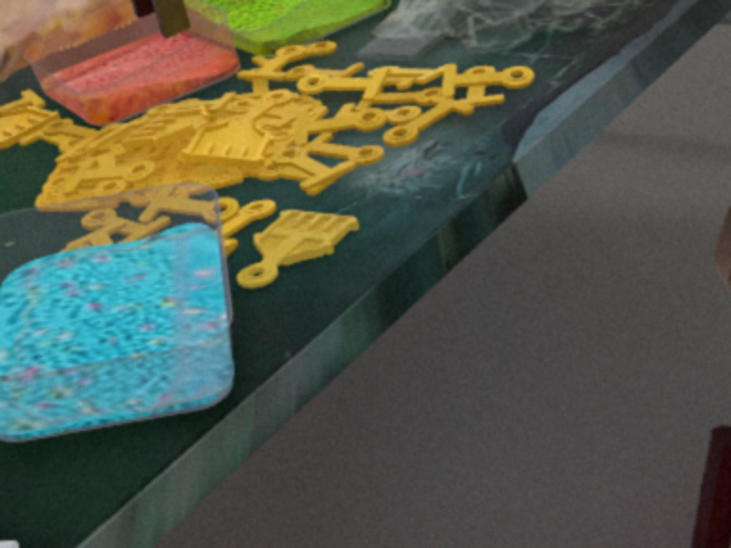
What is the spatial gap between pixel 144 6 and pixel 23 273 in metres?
0.269

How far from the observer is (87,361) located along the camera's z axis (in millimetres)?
722

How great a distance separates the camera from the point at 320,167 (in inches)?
34.69

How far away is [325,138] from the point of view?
920 mm

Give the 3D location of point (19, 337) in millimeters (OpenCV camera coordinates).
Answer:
(-162, 30, 749)

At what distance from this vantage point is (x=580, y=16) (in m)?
1.014

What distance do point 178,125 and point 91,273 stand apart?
180 millimetres

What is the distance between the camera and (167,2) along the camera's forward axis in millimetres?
969

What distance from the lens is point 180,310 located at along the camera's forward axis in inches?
29.49

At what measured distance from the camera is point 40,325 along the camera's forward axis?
0.753 m

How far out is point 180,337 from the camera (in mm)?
730

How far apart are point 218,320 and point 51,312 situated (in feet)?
0.274

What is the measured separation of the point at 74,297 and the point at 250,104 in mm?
244

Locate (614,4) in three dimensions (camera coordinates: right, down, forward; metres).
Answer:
(0.158, -0.171, 1.019)

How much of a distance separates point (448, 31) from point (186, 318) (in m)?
0.361

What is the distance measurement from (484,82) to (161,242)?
244mm

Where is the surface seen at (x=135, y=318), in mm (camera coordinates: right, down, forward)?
(-108, 21, 747)

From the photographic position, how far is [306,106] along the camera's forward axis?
0.961 metres
